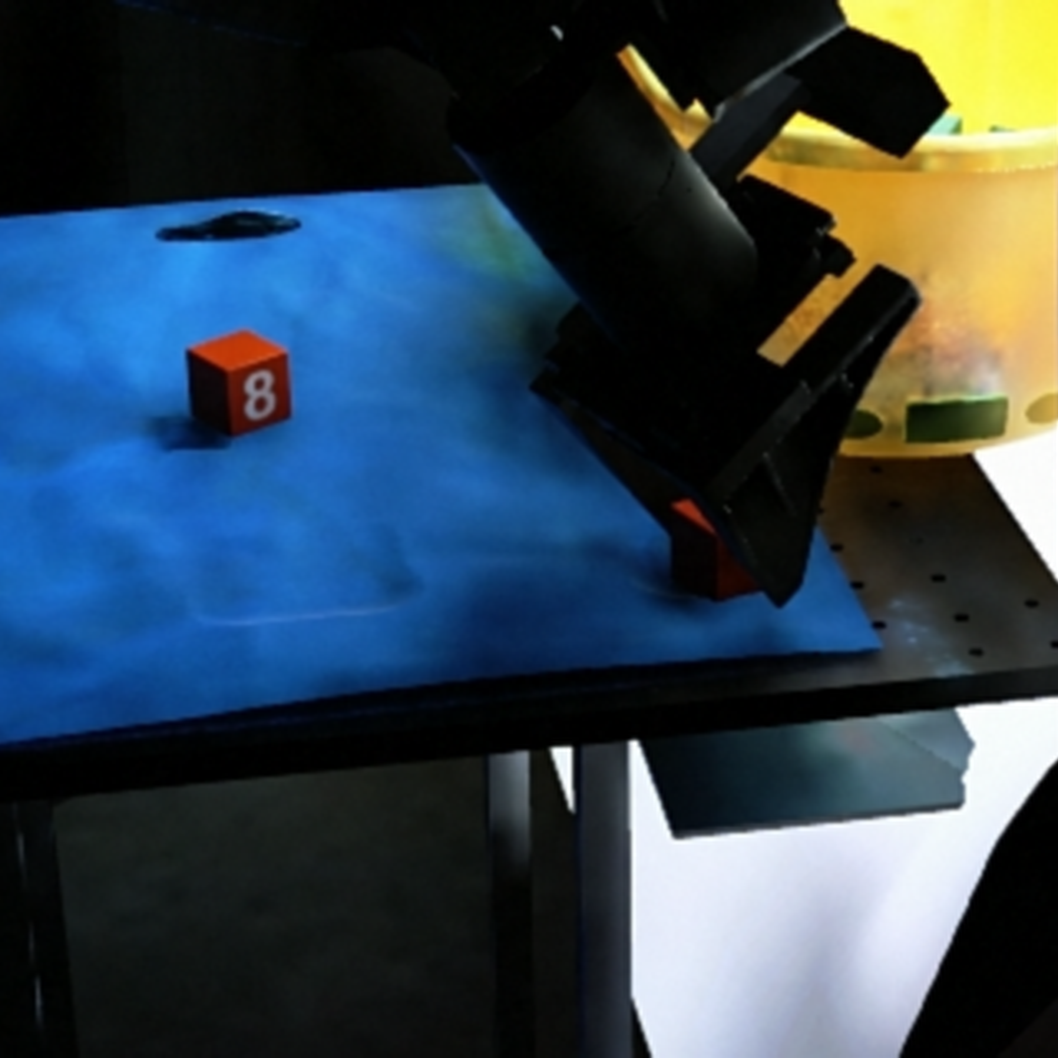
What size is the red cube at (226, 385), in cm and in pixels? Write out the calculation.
Physical size ≈ 4.1 cm
Endpoints: (188, 389), (290, 380)
Size in the image = sqrt((290 - 188)^2 + (389 - 380)^2) = 102 px
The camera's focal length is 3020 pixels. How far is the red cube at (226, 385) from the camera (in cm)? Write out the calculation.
Depth = focal length * physical size / size in the image = 3020 * 4.1 / 102 = 121.4 cm
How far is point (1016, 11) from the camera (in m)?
1.319
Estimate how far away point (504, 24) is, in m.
0.891
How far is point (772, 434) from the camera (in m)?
0.975
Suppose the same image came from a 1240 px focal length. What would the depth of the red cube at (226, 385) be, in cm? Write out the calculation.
Depth = focal length * physical size / size in the image = 1240 * 4.1 / 102 = 49.8 cm
